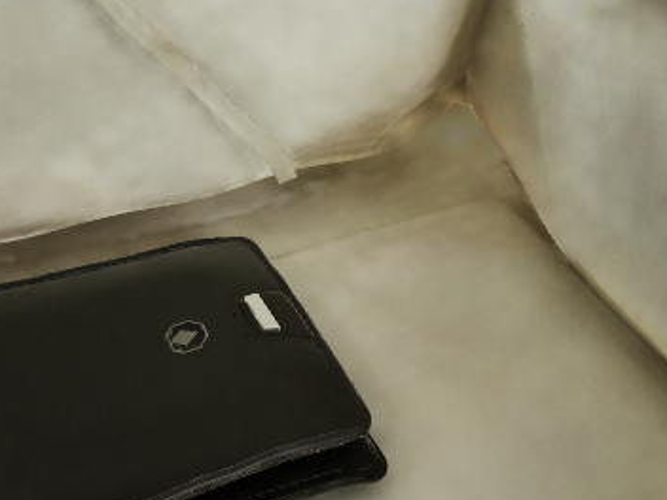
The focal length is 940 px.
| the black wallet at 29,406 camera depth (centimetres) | 21.6 |
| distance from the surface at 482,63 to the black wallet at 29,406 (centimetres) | 19.2 |
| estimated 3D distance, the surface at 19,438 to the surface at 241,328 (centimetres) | 6.0 |
